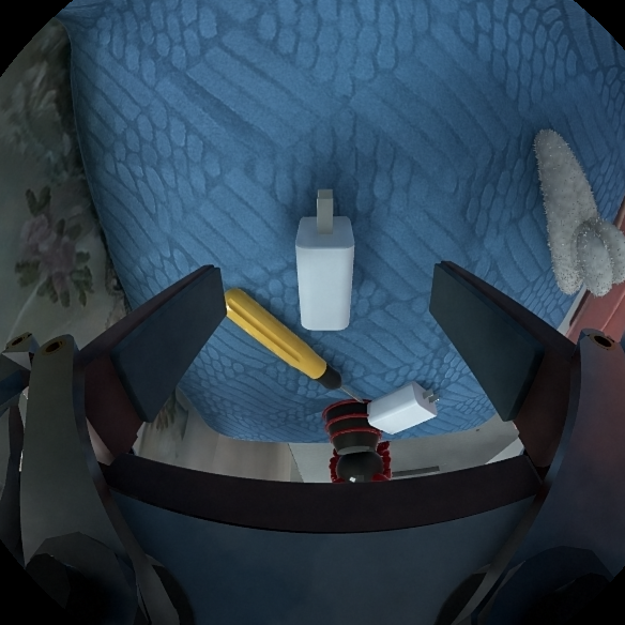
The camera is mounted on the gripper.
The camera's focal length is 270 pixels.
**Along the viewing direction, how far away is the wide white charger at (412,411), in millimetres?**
210

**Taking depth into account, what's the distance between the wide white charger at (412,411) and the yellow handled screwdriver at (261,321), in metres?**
0.146

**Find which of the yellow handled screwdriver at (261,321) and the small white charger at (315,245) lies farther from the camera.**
yellow handled screwdriver

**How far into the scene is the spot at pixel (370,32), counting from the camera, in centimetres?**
6.8

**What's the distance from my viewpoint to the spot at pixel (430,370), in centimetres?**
20.8

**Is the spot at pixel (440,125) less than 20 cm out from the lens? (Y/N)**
Y

